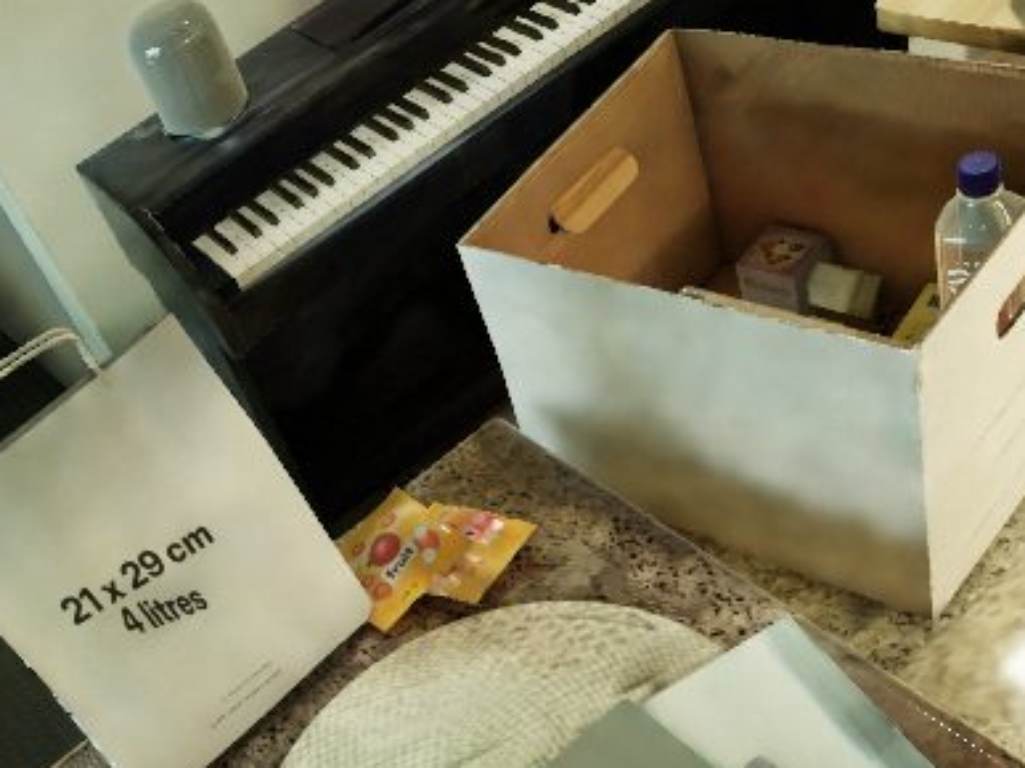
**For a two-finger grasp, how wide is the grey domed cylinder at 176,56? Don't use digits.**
Twelve centimetres

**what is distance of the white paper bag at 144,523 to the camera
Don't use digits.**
One hundred centimetres

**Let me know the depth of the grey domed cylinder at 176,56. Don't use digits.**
One hundred ninety-seven centimetres

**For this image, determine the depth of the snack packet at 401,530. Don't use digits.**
One hundred fifteen centimetres

